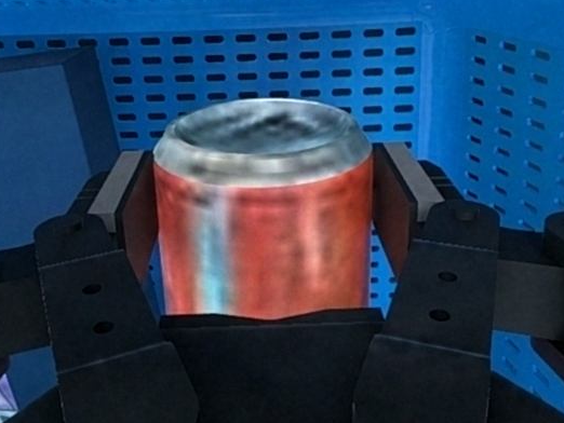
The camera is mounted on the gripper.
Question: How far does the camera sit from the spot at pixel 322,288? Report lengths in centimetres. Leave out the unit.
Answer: 15.0

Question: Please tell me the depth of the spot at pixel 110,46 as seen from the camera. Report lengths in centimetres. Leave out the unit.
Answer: 23.3

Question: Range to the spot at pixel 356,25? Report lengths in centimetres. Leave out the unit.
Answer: 23.0

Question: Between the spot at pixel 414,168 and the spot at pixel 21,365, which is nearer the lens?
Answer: spot at pixel 414,168

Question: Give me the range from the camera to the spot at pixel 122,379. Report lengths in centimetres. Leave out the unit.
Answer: 6.6

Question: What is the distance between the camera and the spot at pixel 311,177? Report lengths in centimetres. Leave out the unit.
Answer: 13.8

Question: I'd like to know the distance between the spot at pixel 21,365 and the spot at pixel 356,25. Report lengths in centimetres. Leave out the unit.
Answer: 18.0

